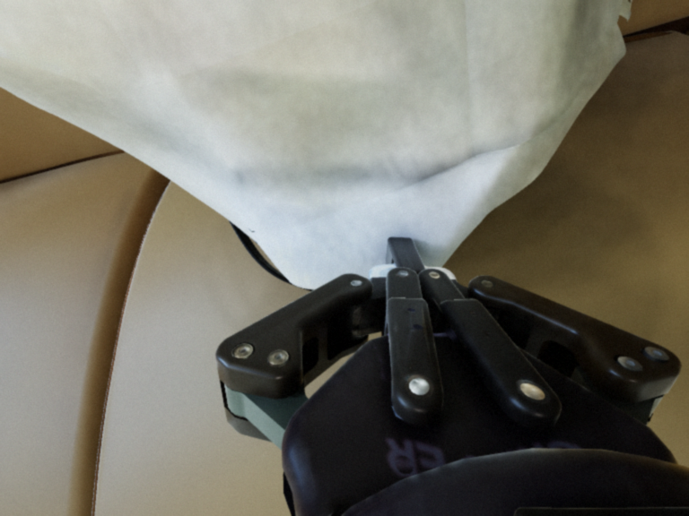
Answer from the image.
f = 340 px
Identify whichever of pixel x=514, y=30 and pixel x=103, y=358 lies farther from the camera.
pixel x=103, y=358
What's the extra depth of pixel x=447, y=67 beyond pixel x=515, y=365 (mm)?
57
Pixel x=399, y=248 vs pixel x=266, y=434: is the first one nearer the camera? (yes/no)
No
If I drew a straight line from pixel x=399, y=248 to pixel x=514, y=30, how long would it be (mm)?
100
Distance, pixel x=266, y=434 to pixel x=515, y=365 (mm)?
64
